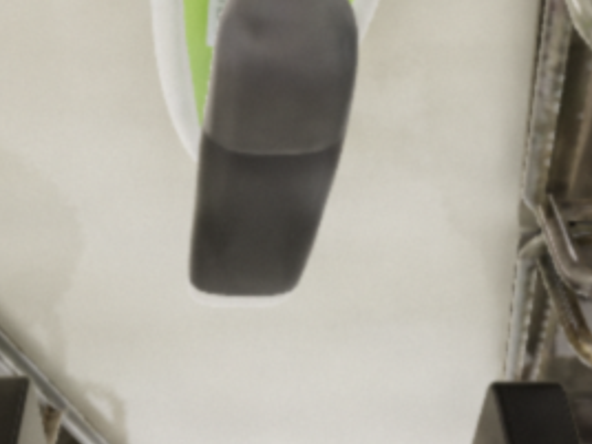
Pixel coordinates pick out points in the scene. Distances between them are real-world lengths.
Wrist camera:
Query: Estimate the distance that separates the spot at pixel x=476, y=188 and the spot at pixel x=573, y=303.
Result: approximately 41 mm
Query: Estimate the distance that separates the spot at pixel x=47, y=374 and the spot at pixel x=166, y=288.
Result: approximately 91 mm
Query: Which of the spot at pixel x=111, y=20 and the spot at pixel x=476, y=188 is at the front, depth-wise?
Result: the spot at pixel x=111, y=20
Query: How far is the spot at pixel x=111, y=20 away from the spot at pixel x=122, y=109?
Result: approximately 32 mm
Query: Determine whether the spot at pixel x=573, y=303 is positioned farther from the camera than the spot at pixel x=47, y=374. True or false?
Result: false
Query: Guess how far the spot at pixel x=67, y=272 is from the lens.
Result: approximately 313 mm
